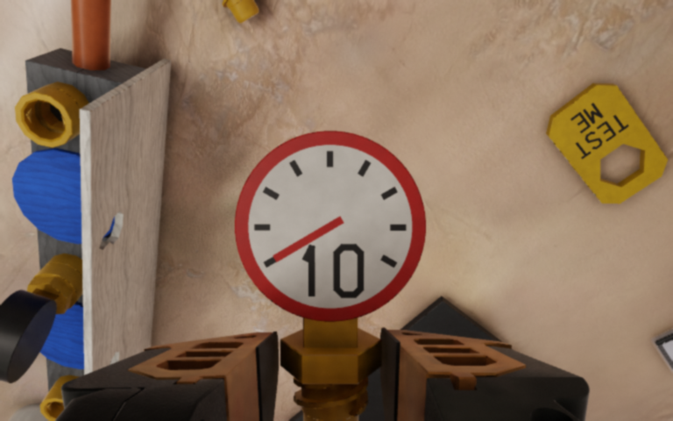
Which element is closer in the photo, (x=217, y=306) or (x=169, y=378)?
(x=169, y=378)

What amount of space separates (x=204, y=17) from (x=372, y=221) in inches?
9.47

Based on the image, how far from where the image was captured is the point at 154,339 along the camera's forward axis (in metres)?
0.44

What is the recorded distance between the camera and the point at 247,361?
0.326 ft

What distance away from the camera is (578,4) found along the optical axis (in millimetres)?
296

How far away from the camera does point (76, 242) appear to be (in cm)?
31.4

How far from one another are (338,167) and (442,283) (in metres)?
0.30

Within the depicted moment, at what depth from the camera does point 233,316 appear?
1.385ft

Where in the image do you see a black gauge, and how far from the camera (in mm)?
(32,305), 267 mm

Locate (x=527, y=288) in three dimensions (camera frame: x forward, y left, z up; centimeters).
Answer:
(39.9, -15.7, -6.3)

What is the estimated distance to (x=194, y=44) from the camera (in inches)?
12.36

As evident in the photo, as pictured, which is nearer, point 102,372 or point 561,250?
point 102,372

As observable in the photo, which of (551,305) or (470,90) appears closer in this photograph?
(470,90)

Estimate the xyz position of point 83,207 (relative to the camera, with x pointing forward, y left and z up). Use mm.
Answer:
(245, 127, 2)

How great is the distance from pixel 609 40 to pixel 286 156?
0.907ft

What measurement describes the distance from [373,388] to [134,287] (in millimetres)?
232

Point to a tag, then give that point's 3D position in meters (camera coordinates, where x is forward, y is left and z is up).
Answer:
(606, 117), at (0.322, -0.179, 0.062)

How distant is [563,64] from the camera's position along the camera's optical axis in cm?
31.3

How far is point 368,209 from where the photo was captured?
0.398 feet

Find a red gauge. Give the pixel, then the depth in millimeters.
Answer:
(364,215), 122 millimeters
